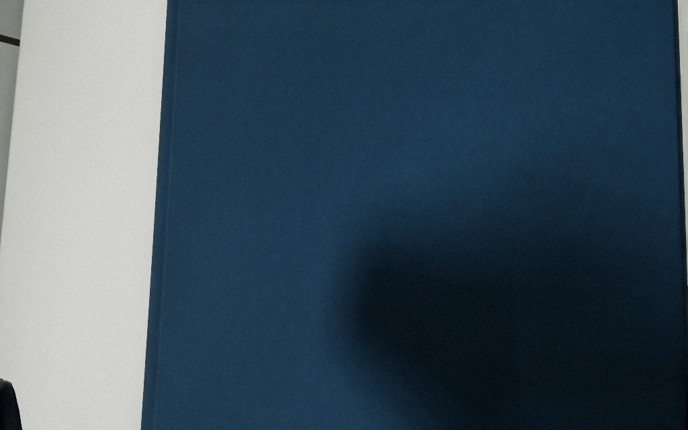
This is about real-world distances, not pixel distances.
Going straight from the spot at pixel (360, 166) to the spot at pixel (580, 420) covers 6.8 centimeters.
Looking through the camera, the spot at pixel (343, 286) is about 16.7 centimeters away.
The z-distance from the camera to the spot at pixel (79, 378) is 28.0 centimeters.
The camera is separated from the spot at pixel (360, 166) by 16.8 centimeters.
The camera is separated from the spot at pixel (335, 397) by 16.5 centimeters.
